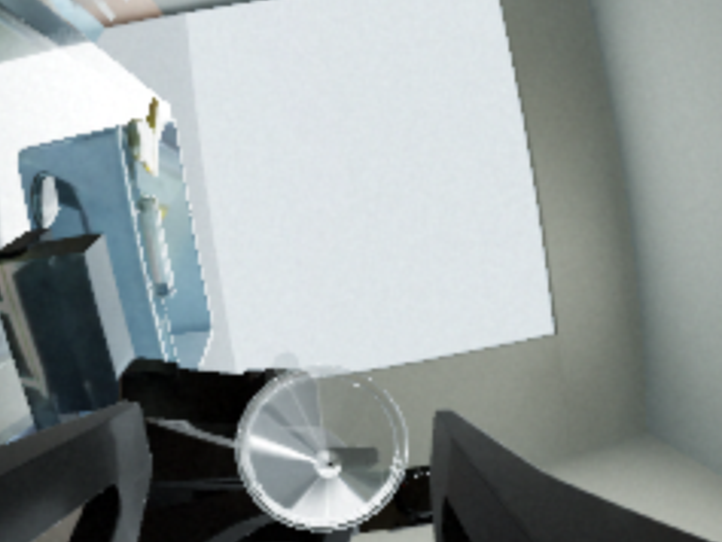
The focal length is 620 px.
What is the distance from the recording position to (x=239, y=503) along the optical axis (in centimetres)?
13.9

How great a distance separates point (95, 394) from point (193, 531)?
1.096 feet

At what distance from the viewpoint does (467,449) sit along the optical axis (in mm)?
71

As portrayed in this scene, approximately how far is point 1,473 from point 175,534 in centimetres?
10.9

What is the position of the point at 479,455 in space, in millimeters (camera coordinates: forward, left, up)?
(68, -14, -21)

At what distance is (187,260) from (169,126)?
6.61 inches

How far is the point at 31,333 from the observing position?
0.42 metres

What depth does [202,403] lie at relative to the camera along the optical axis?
0.22 metres

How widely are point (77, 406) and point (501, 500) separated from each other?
1.505 ft

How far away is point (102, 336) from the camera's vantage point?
42.6 cm

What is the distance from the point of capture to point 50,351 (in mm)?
425

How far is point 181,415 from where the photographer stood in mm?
211

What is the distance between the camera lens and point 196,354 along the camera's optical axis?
691 millimetres

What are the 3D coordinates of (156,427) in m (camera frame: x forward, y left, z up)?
(0.167, 0.058, -0.046)

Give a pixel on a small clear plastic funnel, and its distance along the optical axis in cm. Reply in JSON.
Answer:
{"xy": [324, 406], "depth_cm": 11.5}
